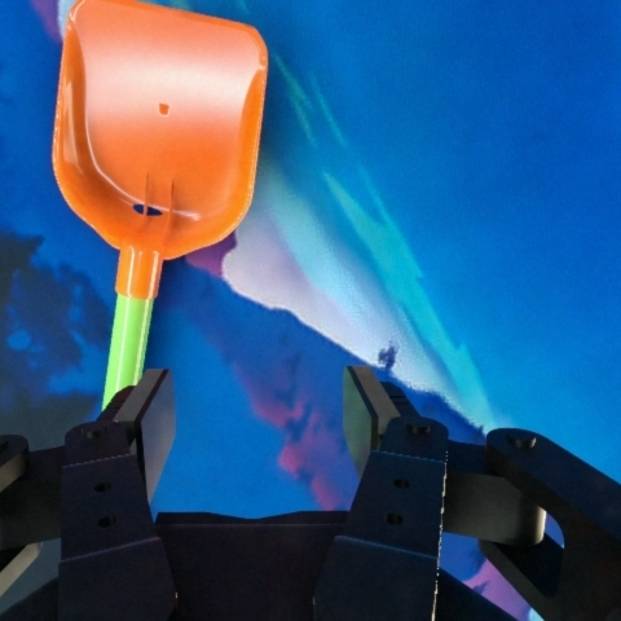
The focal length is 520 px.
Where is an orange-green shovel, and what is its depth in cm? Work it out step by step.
Position in the image: (153, 111)
Endpoints: (64, 198), (241, 219)
Apparent span = sqrt((241 - 64)^2 + (219 - 198)^2) = 178 px
Actual span: about 9.1 cm
Distance = focal length * actual span / apparent span = 520 * 9.1 / 178 = 26.6 cm
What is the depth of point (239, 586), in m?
0.068
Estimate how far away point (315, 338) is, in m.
0.308
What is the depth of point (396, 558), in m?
0.060
